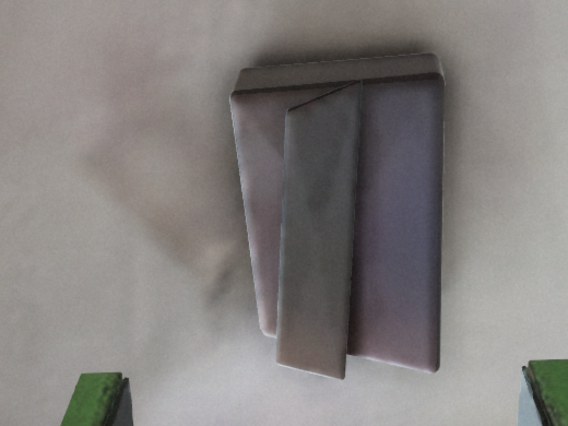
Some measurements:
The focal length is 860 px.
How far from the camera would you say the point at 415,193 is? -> Roughly 19.7 cm.
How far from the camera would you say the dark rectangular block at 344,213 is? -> Roughly 19.8 cm.
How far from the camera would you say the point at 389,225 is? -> Roughly 20.0 cm.
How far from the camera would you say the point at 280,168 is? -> Roughly 19.8 cm.
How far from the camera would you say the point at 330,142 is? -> Roughly 19.3 cm.
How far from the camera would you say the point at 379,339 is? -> Roughly 21.0 cm.
